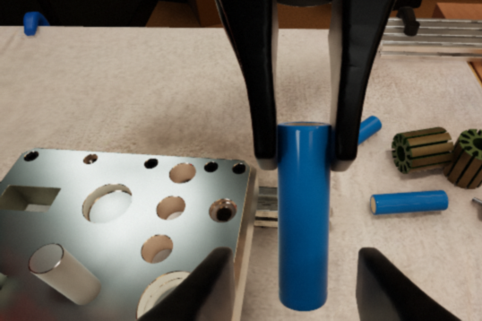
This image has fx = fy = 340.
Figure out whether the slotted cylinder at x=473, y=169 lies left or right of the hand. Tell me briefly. Easy: right.
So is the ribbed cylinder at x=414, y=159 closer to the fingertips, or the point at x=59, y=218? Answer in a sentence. The point at x=59, y=218 is the closer one.
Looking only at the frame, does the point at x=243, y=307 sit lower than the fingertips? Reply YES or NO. YES.
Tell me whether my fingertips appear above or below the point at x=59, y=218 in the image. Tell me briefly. In the image, the fingertips are below the point at x=59, y=218.
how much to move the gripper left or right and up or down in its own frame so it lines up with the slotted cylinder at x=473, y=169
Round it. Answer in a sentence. Move the gripper 16 cm right and 3 cm down.
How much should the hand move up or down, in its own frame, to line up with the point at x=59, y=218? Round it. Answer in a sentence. The TCP, moving up or down in the gripper's own frame to center on the point at x=59, y=218, needs to go 4 cm down.
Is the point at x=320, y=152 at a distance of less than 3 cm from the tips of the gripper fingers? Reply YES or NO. NO
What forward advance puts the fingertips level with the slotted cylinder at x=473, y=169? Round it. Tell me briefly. Approximately 19 cm.
